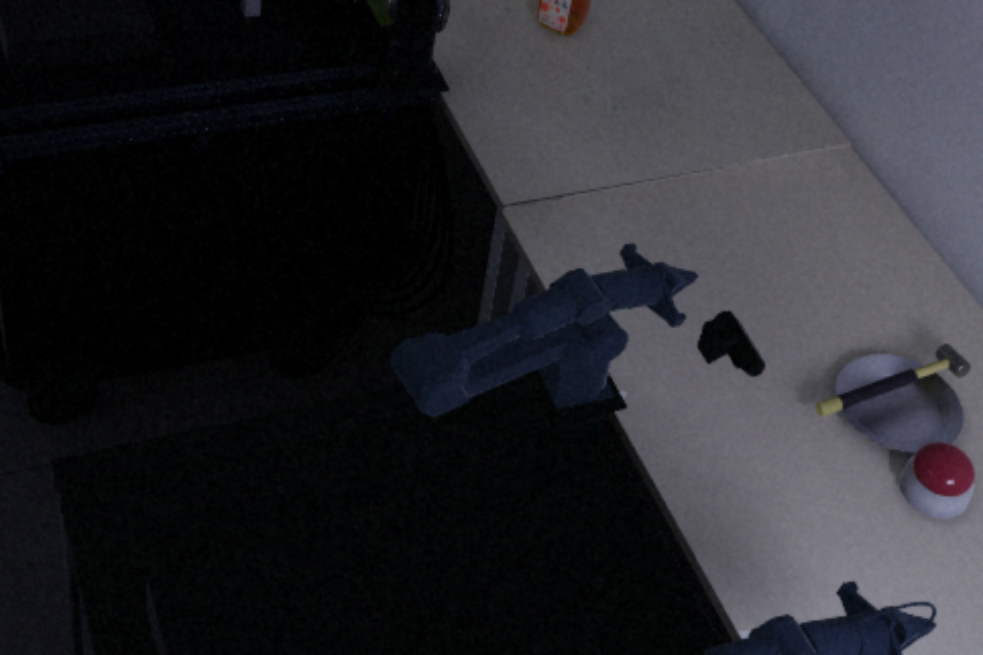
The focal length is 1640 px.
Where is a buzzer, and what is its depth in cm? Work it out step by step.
Position in the image: (941, 464)
Edges: (923, 512), (956, 445)
Size in the image = √((956 − 923)² + (512 − 445)²) = 75 px
Real size ≈ 10.8 cm
Depth = focal length × real size / size in the image = 1640 × 10.8 / 75 = 236.2 cm
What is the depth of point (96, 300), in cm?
302.9
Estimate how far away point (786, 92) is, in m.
3.10
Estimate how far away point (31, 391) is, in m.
3.19
